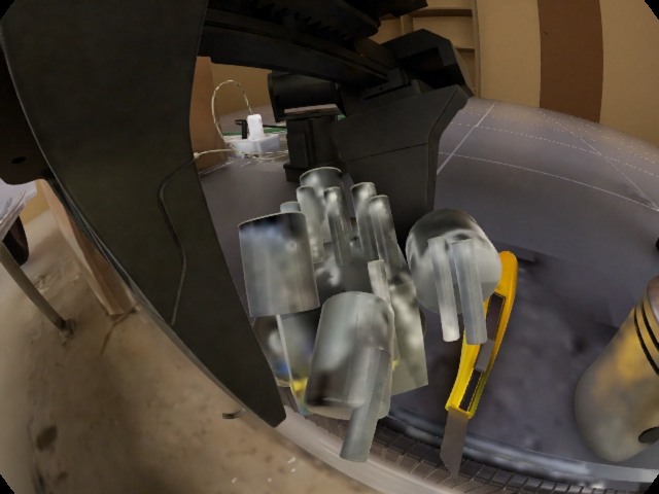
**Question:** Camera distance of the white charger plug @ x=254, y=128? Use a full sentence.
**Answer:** Seen from the camera, the white charger plug @ x=254, y=128 lies at a depth of 0.469 meters.

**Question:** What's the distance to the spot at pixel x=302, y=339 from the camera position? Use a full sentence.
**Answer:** The depth at the spot at pixel x=302, y=339 is 0.073 meters.

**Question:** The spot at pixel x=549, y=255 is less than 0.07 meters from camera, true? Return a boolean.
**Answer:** false

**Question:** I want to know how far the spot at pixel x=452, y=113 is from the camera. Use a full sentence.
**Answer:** From the lens, the spot at pixel x=452, y=113 is about 0.091 meters away.

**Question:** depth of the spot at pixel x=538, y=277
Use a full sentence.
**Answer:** Measured from the camera, the spot at pixel x=538, y=277 is 0.153 meters away.

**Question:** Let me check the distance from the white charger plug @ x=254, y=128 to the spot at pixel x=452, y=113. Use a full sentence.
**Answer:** Between the white charger plug @ x=254, y=128 and the spot at pixel x=452, y=113, the distance is 0.455 meters.

